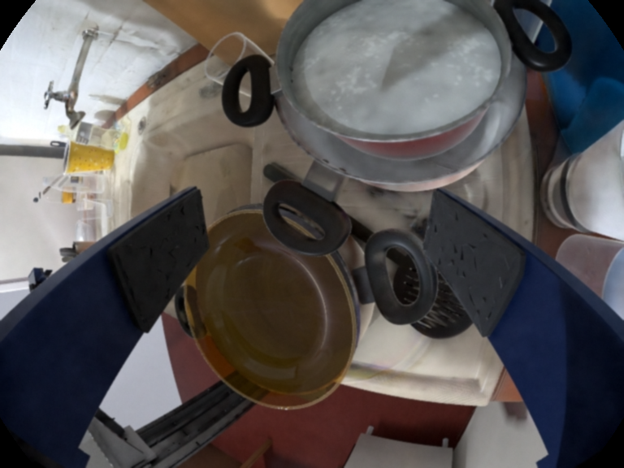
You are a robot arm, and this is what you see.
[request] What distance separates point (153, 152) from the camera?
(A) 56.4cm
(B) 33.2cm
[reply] (A) 56.4cm
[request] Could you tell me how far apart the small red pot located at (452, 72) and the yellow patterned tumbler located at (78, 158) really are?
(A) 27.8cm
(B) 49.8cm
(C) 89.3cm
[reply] (C) 89.3cm
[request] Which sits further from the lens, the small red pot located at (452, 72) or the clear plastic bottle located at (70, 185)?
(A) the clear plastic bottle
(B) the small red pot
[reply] (A) the clear plastic bottle
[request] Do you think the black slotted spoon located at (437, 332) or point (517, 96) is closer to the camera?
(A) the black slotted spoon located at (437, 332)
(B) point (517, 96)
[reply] (B) point (517, 96)
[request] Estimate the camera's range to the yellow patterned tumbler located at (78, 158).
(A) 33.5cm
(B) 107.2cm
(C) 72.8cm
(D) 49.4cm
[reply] (D) 49.4cm
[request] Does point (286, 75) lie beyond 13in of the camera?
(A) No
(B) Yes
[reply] (A) No
